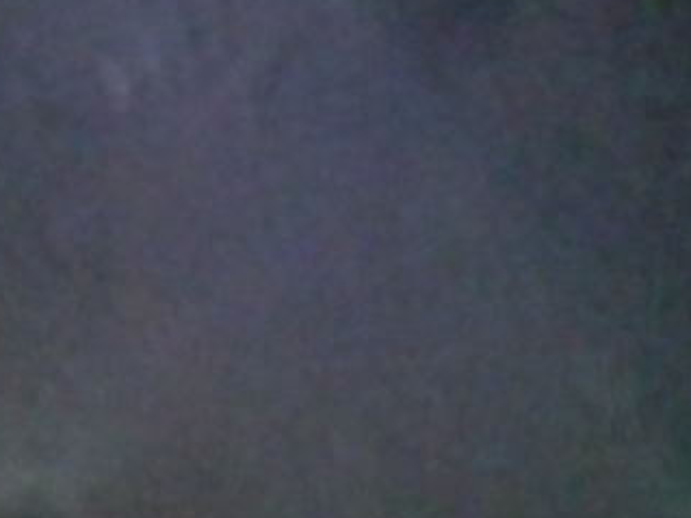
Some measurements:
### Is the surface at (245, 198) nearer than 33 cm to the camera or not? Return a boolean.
true

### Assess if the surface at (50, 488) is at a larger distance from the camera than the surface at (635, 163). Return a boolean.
false

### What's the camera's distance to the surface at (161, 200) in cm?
18.4 cm

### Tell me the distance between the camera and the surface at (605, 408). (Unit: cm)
20.8 cm

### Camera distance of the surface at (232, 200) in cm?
18.7 cm

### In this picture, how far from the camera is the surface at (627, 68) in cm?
20.7 cm

